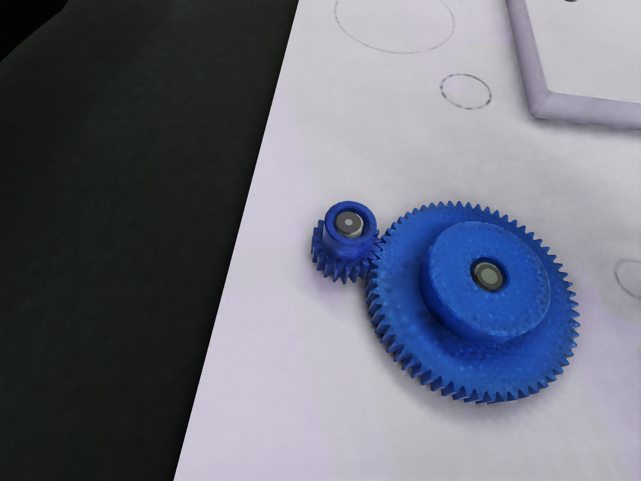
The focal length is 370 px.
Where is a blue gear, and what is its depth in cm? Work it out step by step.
Position in the image: (336, 257)
Endpoints: (325, 278), (366, 206)
Span in the image = √((366 - 325)² + (278 - 206)²) = 83 px
Real span ≈ 2.7 cm
Depth = focal length × real span / span in the image = 370 × 2.7 / 83 = 12.0 cm
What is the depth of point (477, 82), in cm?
17.1
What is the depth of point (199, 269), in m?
0.127
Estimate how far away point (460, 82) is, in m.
0.170
